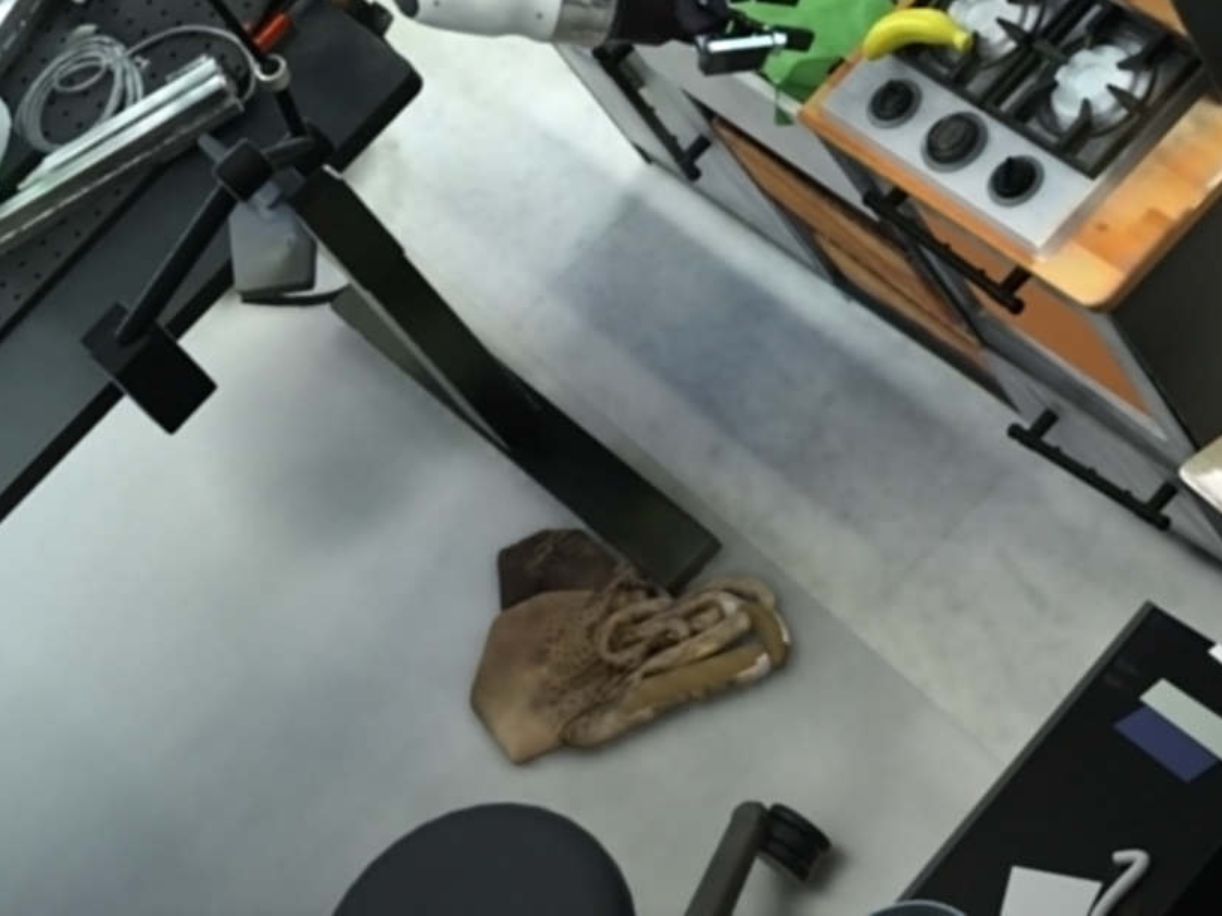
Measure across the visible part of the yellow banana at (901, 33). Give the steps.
Actual span ≈ 8.0 cm
Edge pixels: (866, 37), (959, 28)
Span in pixels = sqrt((959 - 866)^2 + (37 - 28)^2) = 93 px
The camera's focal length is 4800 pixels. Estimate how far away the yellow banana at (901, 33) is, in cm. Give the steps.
Depth = focal length * actual span / span in pixels = 4800 * 8.0 / 93 = 412.9 cm
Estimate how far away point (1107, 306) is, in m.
3.829
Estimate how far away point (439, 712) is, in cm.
468.5
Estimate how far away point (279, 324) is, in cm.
510.6
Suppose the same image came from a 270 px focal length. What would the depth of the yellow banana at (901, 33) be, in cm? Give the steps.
Depth = focal length * actual span / span in pixels = 270 * 8.0 / 93 = 23.2 cm
